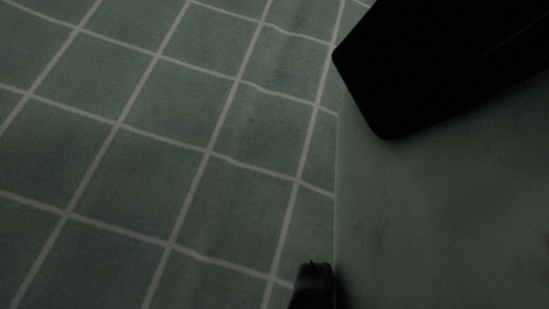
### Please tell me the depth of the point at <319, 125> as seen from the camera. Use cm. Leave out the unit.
26.6

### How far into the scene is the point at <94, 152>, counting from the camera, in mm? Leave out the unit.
229

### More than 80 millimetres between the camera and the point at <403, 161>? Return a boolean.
true

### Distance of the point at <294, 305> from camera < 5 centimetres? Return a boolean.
false

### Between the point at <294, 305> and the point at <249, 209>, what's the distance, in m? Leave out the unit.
0.134

